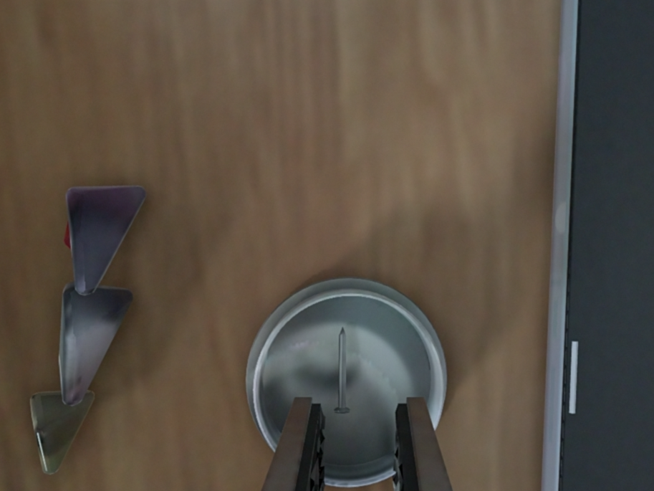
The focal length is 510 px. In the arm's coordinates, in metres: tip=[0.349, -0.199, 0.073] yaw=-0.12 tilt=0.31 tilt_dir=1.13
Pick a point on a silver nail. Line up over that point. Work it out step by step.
Silver nail: at (342, 374)
Where the gripper would land: (350, 408)
Error right in the picture ≈ -0.002 m
Error up in the picture ≈ 0.011 m
Picture right, in the arm's axes = (cos(yaw), sin(yaw)) = (cos(-0.12), sin(-0.12)) = (0.993, -0.120)
Picture up, in the arm's axes = (-sin(yaw), cos(yaw)) = (0.120, 0.993)
Move = error right × picture right + error up × picture up = -0.002 × (0.993, -0.120) + 0.011 × (0.120, 0.993) = (-0.001, 0.011) m
New position = tip + move = (0.349, -0.199) + (-0.001, 0.011) = (0.348, -0.188) m
Distance to move = √((-0.001)² + 0.011²) = 0.011 m
Lined up before moving (within 0.02 m)? 0.011 < 0.02, so yes
